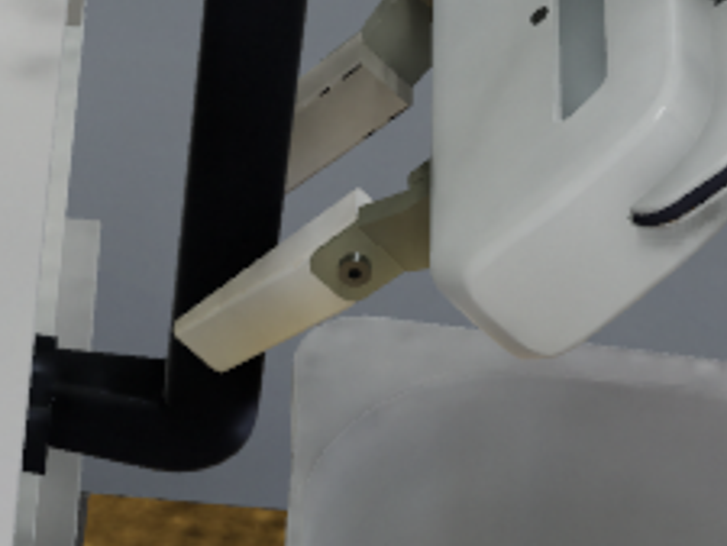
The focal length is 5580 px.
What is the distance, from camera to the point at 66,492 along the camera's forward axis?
5.017 feet

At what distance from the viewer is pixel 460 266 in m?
1.244

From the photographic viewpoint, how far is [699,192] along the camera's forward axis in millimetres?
1223

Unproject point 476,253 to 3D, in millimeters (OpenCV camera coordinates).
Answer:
(25, -4, 1242)

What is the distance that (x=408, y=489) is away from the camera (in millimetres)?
1796

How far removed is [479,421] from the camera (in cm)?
179.4

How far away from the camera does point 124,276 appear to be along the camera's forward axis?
7.490 feet

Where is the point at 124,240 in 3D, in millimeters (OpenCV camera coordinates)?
(-98, -13, 2300)

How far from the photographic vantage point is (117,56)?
239.4 centimetres

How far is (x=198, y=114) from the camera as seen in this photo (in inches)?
52.48

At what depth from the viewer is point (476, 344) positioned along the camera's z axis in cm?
179.3

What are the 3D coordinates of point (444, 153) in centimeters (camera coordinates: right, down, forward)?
(1.8, -2.7, 128.1)
